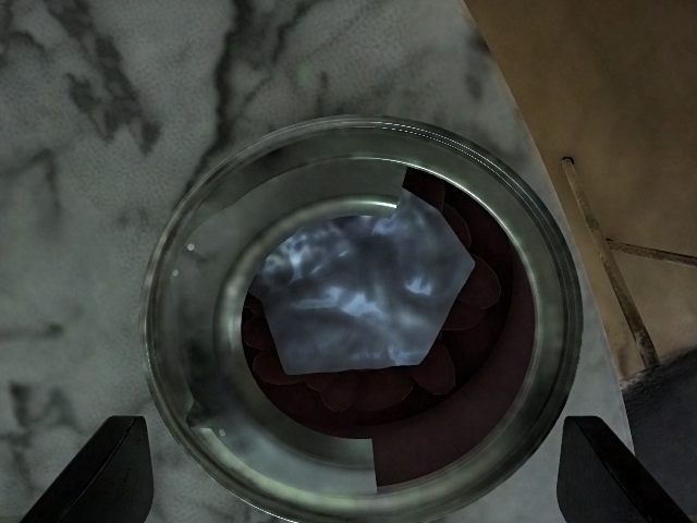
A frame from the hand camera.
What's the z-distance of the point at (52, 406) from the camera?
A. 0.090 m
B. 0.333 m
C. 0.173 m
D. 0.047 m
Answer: C.
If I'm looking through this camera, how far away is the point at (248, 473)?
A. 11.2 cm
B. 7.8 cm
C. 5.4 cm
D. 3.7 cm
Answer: A.
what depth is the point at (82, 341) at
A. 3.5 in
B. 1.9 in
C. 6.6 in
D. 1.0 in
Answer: C.
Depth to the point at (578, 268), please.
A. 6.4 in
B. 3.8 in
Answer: A.
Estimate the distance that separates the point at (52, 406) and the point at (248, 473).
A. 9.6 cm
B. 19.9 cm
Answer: A.
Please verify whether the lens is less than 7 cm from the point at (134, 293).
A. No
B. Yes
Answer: A.
